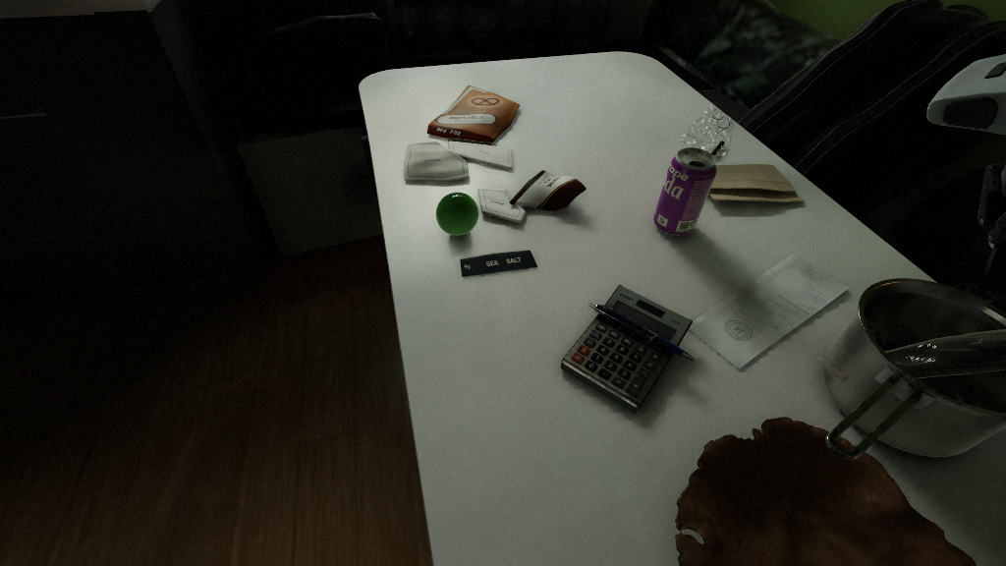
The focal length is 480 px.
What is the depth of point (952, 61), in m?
0.913
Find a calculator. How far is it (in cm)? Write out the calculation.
Pixel: (631, 364)
Endpoints: (578, 338), (655, 384)
Size in pixels = √((655 − 578)² + (384 − 338)²) = 90 px
Physical size ≈ 10.2 cm
Distance from the camera = focal length × physical size / size in pixels = 480 × 10.2 / 90 = 54.4 cm
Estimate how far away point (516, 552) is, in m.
0.427
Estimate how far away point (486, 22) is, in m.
1.658
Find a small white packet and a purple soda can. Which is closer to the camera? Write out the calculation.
Small white packet: at (494, 202), depth ≈ 78.3 cm
Purple soda can: at (688, 170), depth ≈ 66.7 cm
Compare the depths: 66.7 < 78.3
Answer: purple soda can
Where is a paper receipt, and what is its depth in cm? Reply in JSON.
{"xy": [783, 301], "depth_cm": 65.0}
